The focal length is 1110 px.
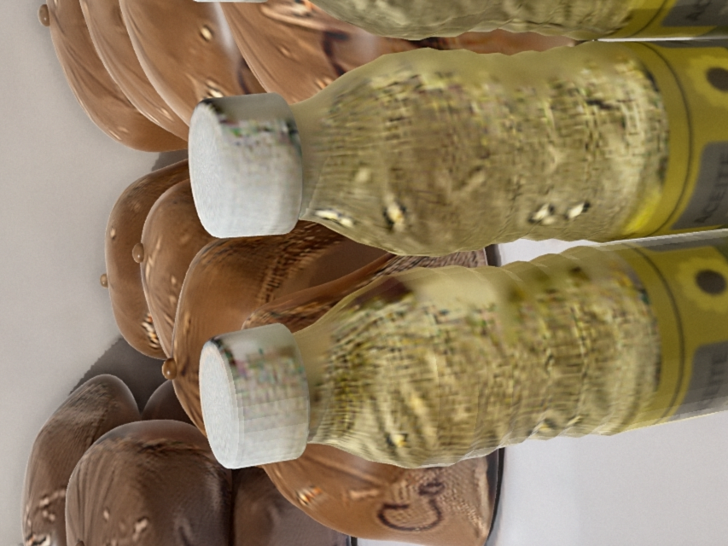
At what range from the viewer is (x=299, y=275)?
0.517m

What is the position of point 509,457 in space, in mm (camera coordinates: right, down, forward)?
(62, 79, 473)

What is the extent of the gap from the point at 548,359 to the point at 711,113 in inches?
2.68

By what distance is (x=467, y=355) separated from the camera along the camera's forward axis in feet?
0.796

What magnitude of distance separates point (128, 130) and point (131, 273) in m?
0.085

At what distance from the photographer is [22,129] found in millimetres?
695

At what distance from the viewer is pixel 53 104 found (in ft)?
2.295

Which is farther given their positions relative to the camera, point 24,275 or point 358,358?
point 24,275

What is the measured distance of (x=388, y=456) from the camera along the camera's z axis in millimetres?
250

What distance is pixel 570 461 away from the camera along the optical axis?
430 mm

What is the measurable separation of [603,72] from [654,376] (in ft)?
0.237

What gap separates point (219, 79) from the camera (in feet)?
1.444

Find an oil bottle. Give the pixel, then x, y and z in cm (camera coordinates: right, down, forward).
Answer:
(605,126), at (5.3, -3.2, 24.6)

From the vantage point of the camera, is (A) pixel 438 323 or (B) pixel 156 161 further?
(B) pixel 156 161

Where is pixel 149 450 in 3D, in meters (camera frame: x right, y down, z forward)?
(-0.115, 0.095, 0.600)

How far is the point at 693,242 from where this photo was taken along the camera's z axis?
283 mm

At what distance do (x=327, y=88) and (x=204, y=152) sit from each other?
3.1 cm

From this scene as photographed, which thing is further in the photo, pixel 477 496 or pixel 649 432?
pixel 477 496
